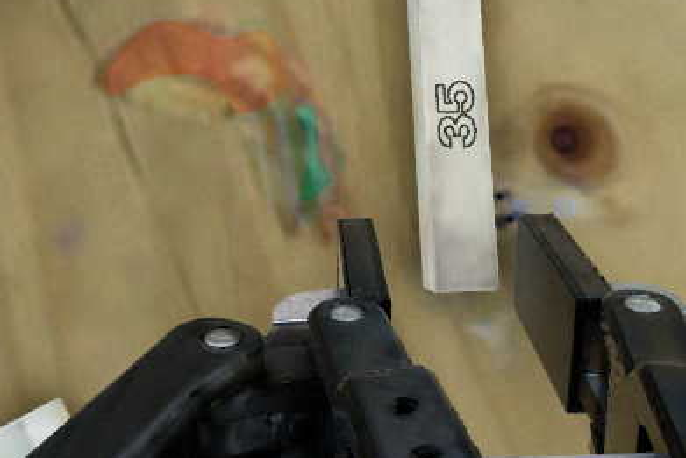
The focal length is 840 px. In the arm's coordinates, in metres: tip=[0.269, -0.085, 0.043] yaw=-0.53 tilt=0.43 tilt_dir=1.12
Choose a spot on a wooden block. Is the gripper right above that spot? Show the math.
Wooden block: pixel (455, 102)
Going straight down, the gripper lands at: (437, 261)
Gap right in the image ≈ 0.005 m
Gap up in the image ≈ 0.034 m
Image right, in the arm's axes = (cos(yaw), sin(yaw)) = (cos(-0.53), sin(-0.53)) = (0.863, -0.506)
Image up, in the arm's axes = (-sin(yaw), cos(yaw)) = (0.506, 0.863)
Move = gap right · image right + gap up · image up = 0.005 · (0.863, -0.506) + 0.034 · (0.506, 0.863) = (0.022, 0.027) m
New position = tip + move = (0.269, -0.085) + (0.022, 0.027) = (0.291, -0.058) m
Length of the move = √(0.022² + 0.027²) = 0.035 m
Lined up (within 0.02 m)? 0.035 ≥ 0.02, so no
